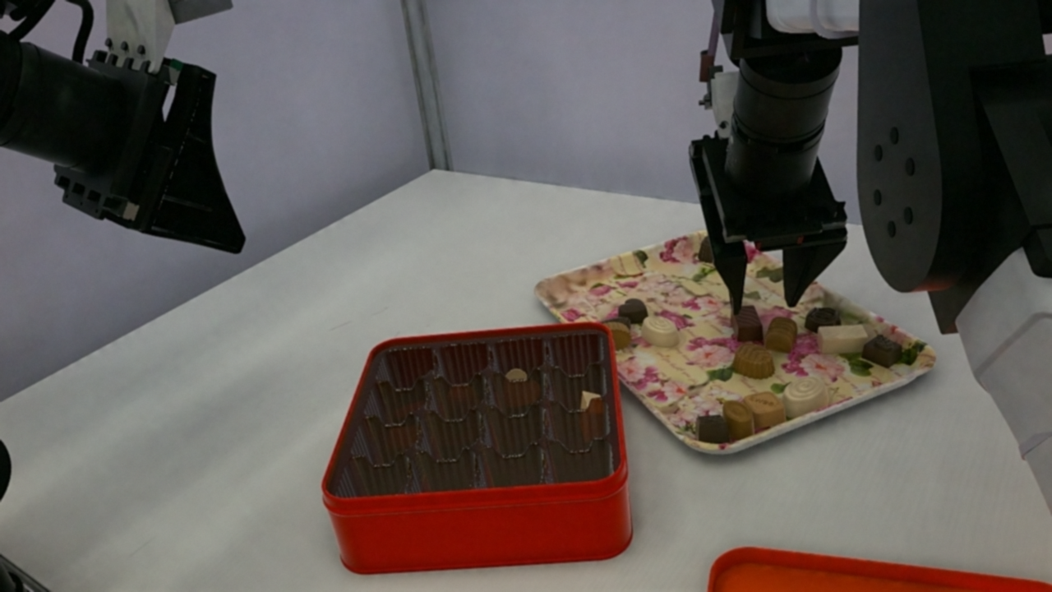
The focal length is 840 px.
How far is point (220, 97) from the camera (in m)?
0.91
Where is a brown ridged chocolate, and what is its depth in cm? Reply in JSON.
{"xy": [748, 355], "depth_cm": 64.1}
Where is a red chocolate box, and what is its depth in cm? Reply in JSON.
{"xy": [400, 532], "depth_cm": 49.9}
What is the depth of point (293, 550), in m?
0.54
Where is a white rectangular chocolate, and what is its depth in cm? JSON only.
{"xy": [851, 343], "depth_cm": 65.0}
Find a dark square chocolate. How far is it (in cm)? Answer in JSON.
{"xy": [875, 346], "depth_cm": 63.6}
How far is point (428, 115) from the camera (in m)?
1.16
